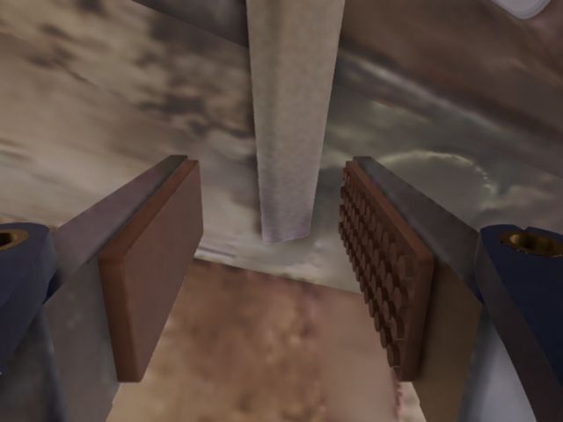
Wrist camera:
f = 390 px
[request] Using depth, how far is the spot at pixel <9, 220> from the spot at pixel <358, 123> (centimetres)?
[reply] about 17.2 centimetres
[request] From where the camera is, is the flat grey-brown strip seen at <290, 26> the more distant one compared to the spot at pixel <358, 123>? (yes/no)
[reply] no
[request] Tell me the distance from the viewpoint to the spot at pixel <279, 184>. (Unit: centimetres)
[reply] about 16.8 centimetres
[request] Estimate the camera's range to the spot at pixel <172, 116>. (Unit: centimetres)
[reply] about 14.4 centimetres
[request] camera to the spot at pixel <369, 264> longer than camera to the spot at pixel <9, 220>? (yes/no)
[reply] no
